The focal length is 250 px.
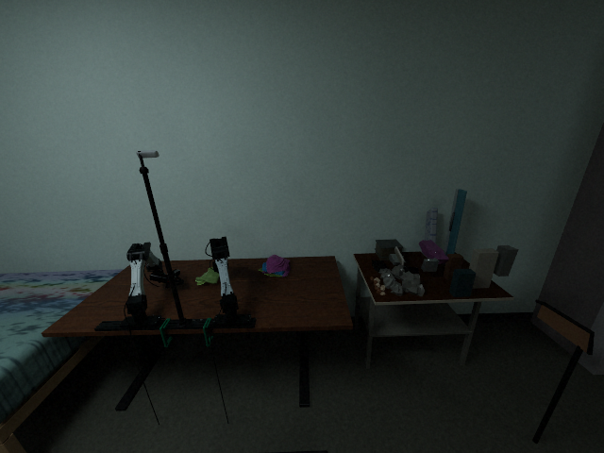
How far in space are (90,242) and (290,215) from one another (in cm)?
166.6

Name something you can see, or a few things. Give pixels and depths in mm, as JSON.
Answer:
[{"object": "purple cloth", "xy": [273, 260], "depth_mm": 1881}]

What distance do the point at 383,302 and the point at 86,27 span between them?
2.466 m

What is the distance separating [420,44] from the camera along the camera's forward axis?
61.15 inches

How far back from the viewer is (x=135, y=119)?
67.24 inches

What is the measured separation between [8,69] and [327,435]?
10.072 ft

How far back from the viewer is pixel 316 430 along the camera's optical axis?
1526mm

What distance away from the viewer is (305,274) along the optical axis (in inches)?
72.01

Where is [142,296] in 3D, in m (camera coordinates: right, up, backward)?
(-0.863, -0.381, -1.345)

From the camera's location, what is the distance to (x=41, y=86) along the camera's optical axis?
64.45 inches

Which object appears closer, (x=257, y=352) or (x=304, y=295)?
(x=304, y=295)

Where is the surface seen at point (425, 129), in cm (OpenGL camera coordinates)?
(86.0, 67.5, -173.0)

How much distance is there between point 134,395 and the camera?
1.757 metres

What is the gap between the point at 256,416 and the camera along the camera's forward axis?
5.292 feet

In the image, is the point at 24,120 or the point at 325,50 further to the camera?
the point at 24,120

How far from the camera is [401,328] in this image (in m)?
1.829

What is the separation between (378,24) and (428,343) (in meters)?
2.395

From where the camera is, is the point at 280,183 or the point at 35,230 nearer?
the point at 280,183
